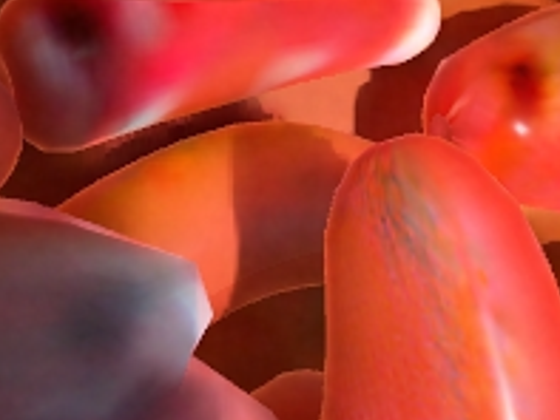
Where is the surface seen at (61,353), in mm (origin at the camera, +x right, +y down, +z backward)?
(-17, 11, -85)

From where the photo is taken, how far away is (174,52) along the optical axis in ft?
0.431

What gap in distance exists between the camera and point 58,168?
15.9 centimetres

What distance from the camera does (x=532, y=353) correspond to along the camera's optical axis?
102 millimetres

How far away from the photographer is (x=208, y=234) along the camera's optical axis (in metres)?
0.141

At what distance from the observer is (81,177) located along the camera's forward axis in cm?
16.4

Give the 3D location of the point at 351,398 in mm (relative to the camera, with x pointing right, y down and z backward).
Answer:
(7, 18, -108)

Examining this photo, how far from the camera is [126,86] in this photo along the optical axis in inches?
5.12

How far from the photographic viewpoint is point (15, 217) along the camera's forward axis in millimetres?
90

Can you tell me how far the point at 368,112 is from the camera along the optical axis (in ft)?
0.607

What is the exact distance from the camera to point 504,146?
149 millimetres
